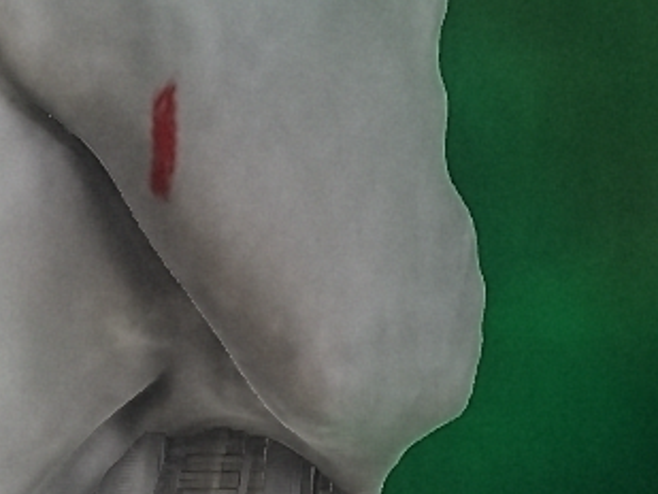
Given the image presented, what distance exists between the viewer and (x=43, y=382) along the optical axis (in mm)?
117

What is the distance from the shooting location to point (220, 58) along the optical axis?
12.6 cm

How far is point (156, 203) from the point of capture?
11.1cm

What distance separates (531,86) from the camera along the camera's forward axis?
21.5 cm

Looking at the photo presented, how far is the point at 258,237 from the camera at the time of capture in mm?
112

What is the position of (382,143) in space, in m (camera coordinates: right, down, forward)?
(0.010, -0.021, 0.138)

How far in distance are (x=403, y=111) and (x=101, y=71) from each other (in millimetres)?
64

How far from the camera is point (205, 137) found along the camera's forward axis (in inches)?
4.52

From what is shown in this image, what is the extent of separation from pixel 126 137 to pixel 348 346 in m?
0.055

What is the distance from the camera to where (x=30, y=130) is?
0.125 meters

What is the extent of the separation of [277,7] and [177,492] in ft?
0.351

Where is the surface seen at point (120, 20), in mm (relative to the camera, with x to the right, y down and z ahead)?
(-42, -44, 129)

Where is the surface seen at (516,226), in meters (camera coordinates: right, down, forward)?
(0.055, -0.005, 0.205)

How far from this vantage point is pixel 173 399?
5.72 inches

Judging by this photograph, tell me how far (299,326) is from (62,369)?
0.047 metres

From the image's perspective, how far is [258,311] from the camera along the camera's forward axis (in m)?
0.109
